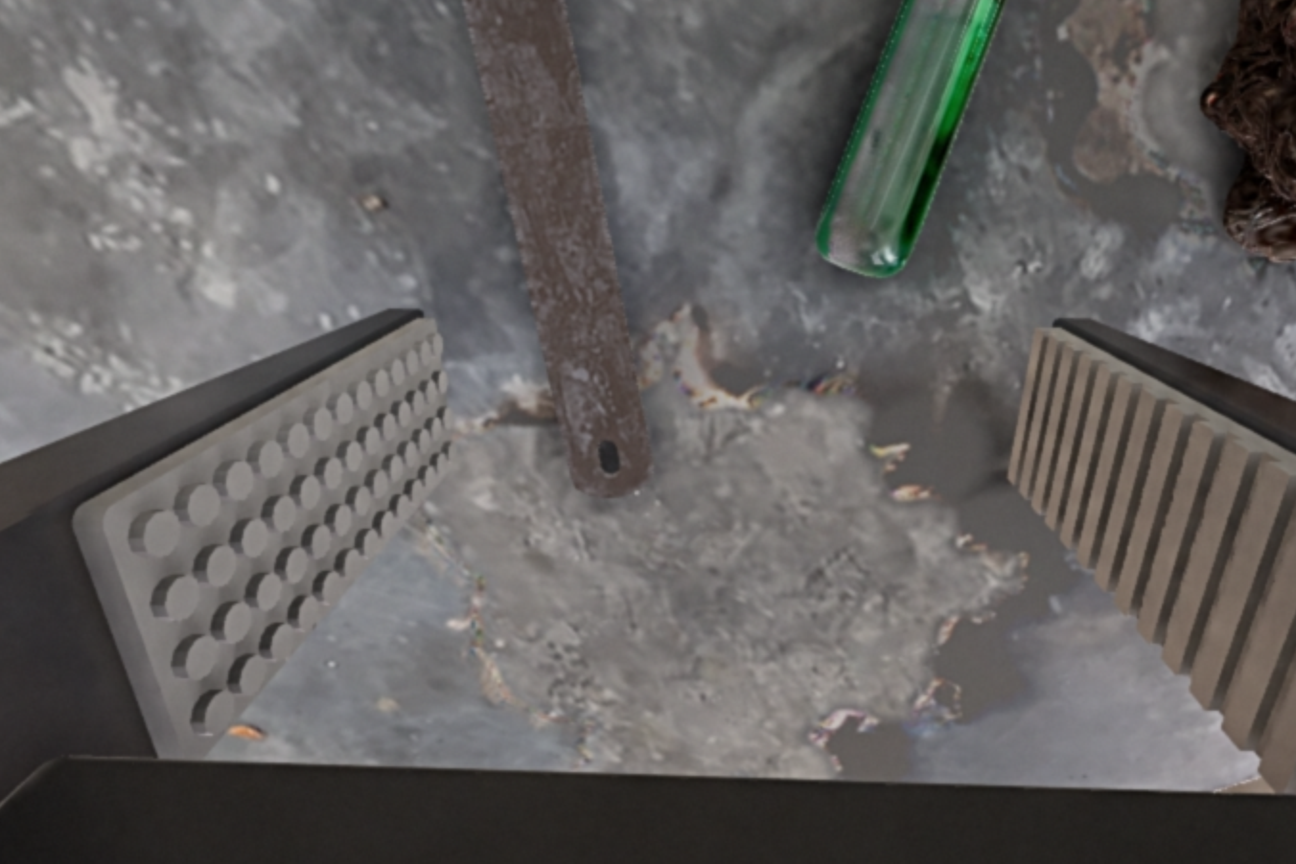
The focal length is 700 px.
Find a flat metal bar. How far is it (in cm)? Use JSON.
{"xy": [507, 41], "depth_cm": 17.2}
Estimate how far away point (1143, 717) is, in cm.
23.7
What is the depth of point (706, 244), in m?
0.19
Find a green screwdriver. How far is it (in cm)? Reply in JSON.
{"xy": [896, 188], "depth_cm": 16.0}
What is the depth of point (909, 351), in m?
0.20
